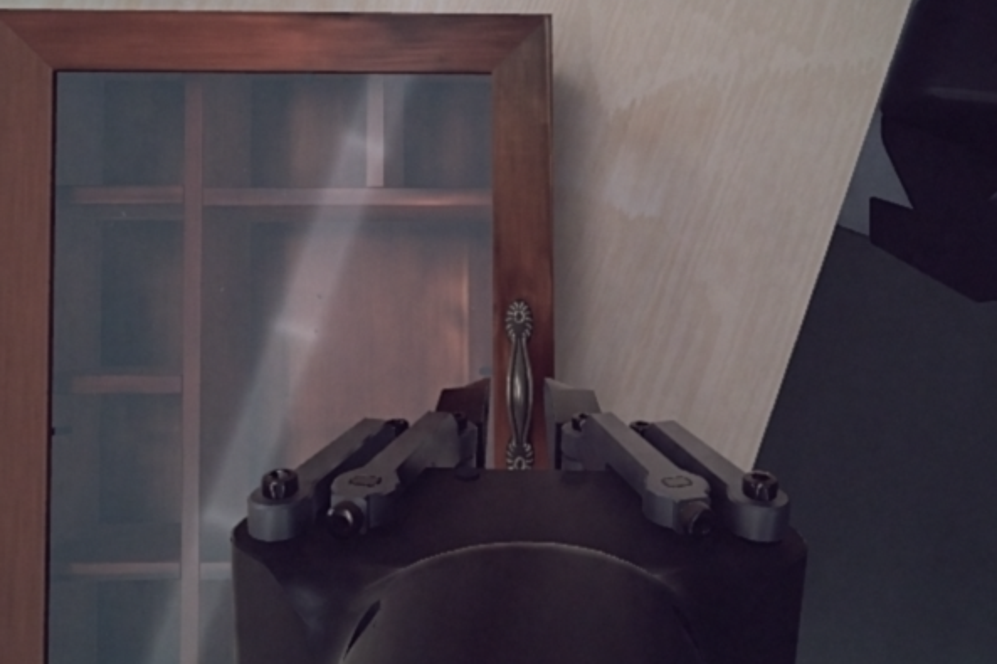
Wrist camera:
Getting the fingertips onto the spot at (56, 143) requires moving 16 cm left, 8 cm up and 4 cm forward.
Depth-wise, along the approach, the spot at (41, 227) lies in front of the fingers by 3 cm.
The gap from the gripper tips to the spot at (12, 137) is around 19 cm.
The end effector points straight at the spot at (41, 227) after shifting 16 cm left and 5 cm up.
